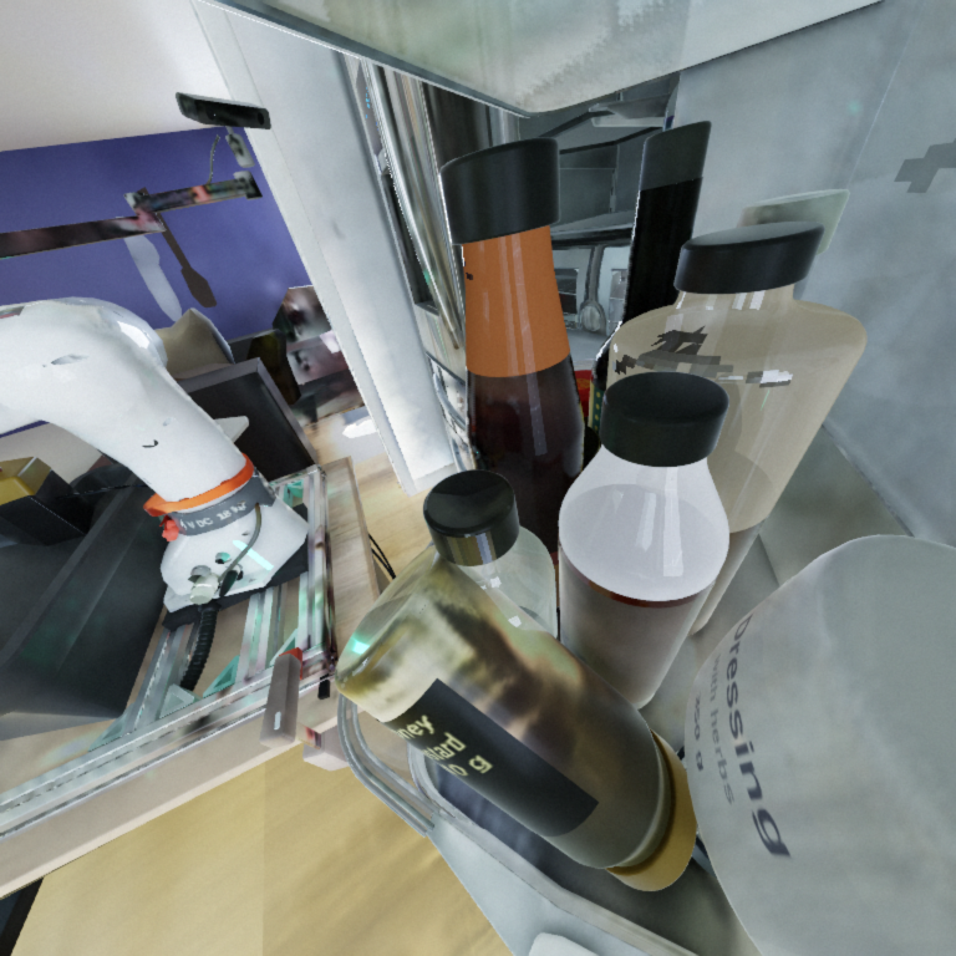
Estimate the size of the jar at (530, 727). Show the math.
True size ≈ 13.0 cm
Edges: (370, 607), (665, 828)
Size in the image = √((665 - 370)² + (828 - 607)²) = 369 px
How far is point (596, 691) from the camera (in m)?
0.119
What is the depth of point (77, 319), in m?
0.277
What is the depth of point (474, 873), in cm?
8.3
